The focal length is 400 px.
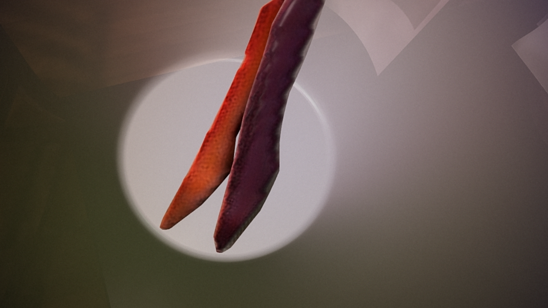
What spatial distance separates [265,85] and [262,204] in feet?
0.27

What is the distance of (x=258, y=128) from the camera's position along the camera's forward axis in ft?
0.82

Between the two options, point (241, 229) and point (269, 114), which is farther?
point (241, 229)

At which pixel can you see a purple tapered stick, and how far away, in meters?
(302,21), 0.232 meters

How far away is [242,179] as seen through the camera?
0.856 feet

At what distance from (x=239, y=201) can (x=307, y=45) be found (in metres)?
0.11

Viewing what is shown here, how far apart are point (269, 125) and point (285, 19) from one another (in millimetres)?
64

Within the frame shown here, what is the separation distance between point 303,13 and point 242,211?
132mm

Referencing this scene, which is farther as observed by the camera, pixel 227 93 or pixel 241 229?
pixel 241 229

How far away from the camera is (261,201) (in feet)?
0.89

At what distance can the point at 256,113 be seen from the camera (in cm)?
24.6

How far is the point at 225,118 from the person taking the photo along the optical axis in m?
0.25

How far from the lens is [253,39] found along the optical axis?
0.787 feet

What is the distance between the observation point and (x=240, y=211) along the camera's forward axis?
26.9 centimetres

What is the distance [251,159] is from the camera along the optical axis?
25.7 cm

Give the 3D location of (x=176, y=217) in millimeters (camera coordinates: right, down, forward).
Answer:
(-67, 44, 274)

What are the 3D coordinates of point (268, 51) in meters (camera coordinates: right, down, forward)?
(-0.003, -0.060, 0.234)
